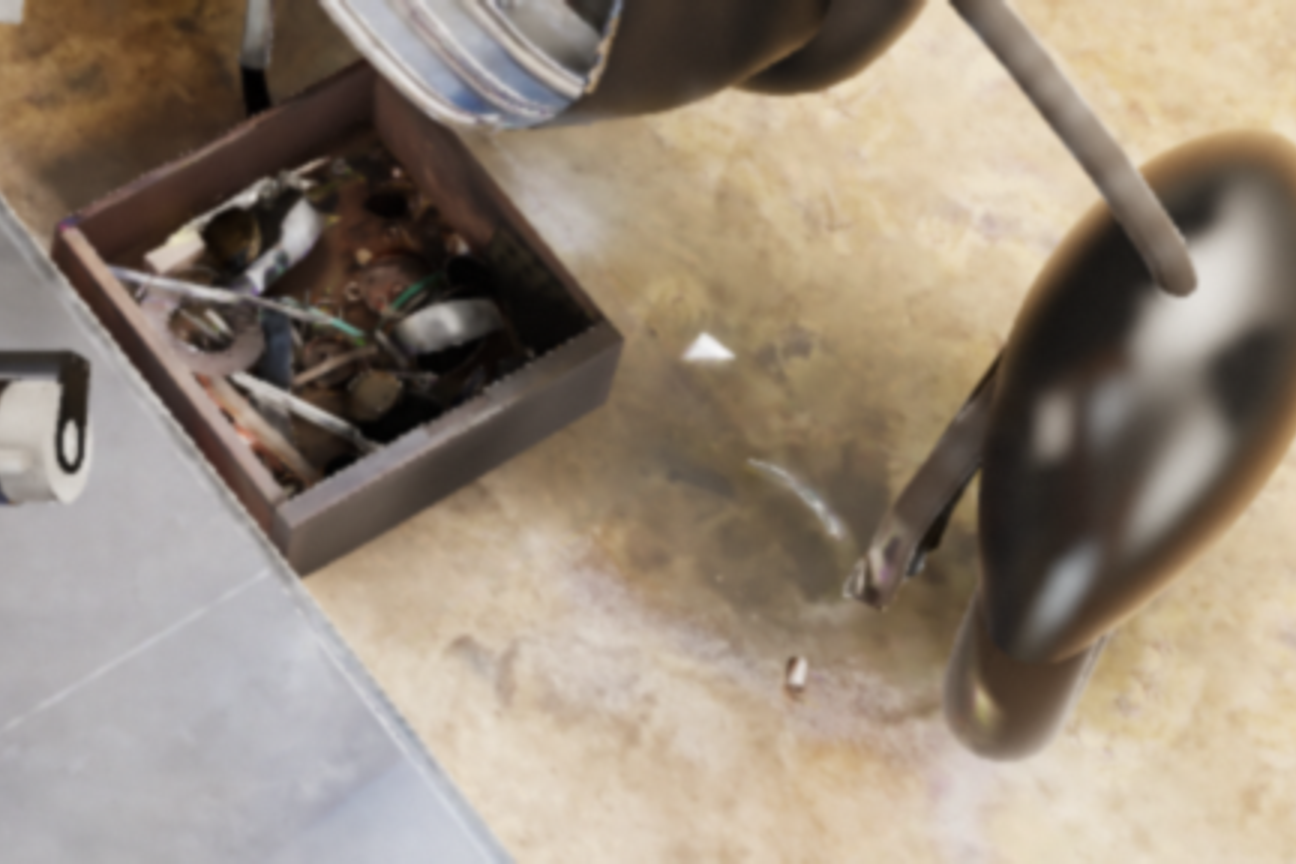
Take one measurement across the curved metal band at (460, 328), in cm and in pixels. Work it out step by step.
True span ≈ 8.5 cm
Edge pixels: (390, 334), (503, 325)
Apparent span = √((503 − 390)² + (334 − 325)²) = 113 px
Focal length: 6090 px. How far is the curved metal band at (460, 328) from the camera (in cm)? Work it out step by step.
Depth = focal length × true span / apparent span = 6090 × 8.5 / 113 = 458.1 cm
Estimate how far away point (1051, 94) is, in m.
4.072
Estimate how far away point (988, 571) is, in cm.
411.0
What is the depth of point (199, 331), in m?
4.531
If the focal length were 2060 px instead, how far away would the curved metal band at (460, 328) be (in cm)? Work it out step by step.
Depth = focal length × true span / apparent span = 2060 × 8.5 / 113 = 155.0 cm
